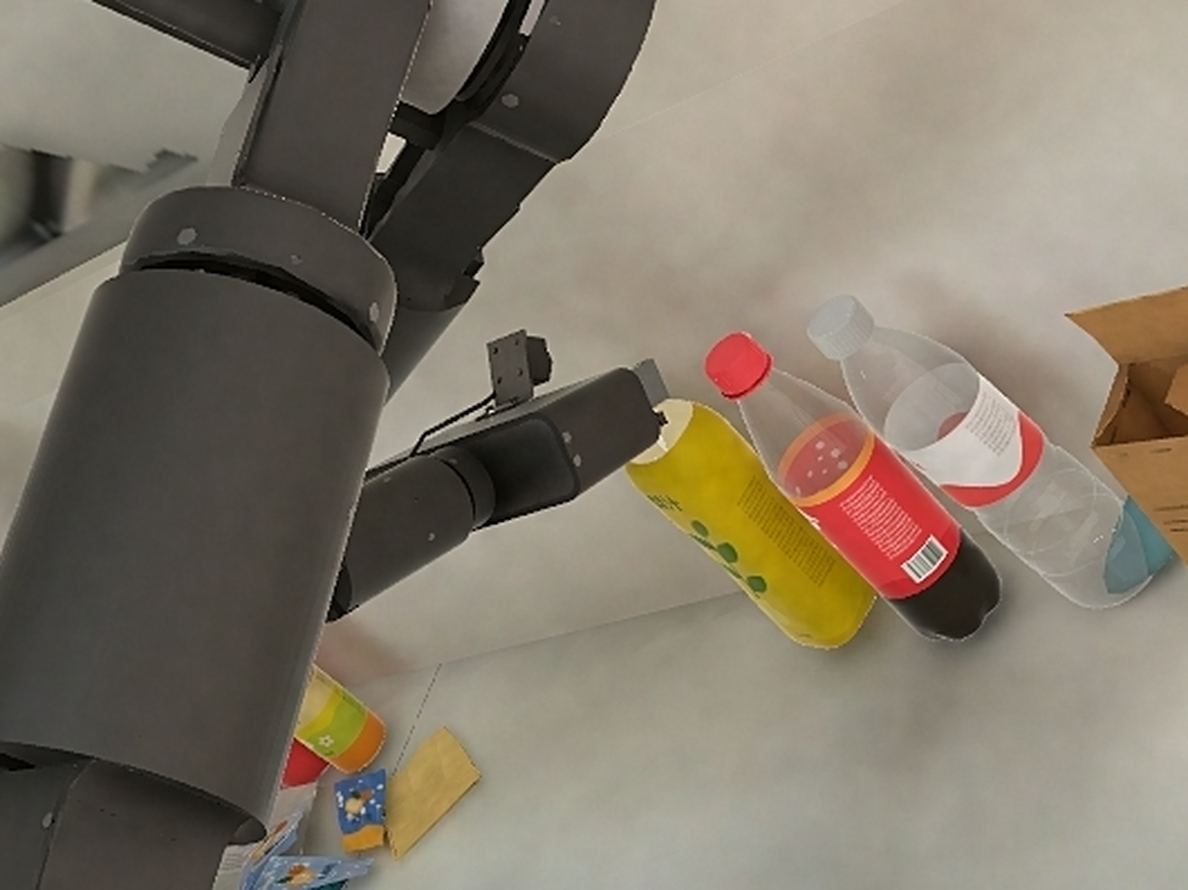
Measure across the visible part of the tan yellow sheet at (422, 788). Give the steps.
Physical size ≈ 7.6 cm
Opposite edges: (385, 826), (463, 748)
Apparent size = sqrt((463 - 385)^2 + (826 - 748)^2) = 110 px
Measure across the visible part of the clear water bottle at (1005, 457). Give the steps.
Physical size ≈ 5.6 cm
Opposite edges: (964, 506), (1035, 423)
Apparent size = sqrt((1035 - 964)^2 + (506 - 423)^2) = 109 px
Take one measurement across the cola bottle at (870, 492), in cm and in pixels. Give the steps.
Physical size ≈ 5.7 cm
Opposite edges: (824, 535), (903, 463)
Apparent size = sqrt((903 - 824)^2 + (535 - 463)^2) = 107 px
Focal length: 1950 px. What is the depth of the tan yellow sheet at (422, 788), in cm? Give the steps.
Depth = focal length * physical size / apparent size = 1950 * 7.6 / 110 = 134.7 cm
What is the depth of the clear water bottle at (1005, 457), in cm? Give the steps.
Depth = focal length * physical size / apparent size = 1950 * 5.6 / 109 = 100.2 cm
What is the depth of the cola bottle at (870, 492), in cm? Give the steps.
Depth = focal length * physical size / apparent size = 1950 * 5.7 / 107 = 103.9 cm
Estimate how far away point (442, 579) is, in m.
1.360
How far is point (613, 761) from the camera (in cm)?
123.5
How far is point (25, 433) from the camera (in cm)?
136.9
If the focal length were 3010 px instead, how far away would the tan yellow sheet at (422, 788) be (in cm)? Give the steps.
Depth = focal length * physical size / apparent size = 3010 * 7.6 / 110 = 208.0 cm
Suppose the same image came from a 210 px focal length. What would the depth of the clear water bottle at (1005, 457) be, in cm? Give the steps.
Depth = focal length * physical size / apparent size = 210 * 5.6 / 109 = 10.8 cm
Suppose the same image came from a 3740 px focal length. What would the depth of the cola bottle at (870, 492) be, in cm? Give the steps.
Depth = focal length * physical size / apparent size = 3740 * 5.7 / 107 = 199.2 cm
